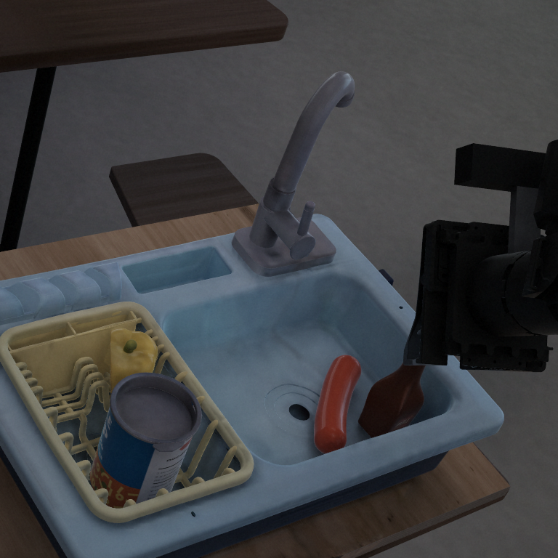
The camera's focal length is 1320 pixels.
Of the yellow dish rack @ (65, 345) and the spot at pixel (357, 277), the lower depth value goes to the yellow dish rack @ (65, 345).
Along the camera's viewing axis, the spot at pixel (209, 314) is 108.2 cm out.
The distance of the grey faucet handle @ (307, 213) from the grey faucet spout @ (285, 189) is about 3.6 cm.
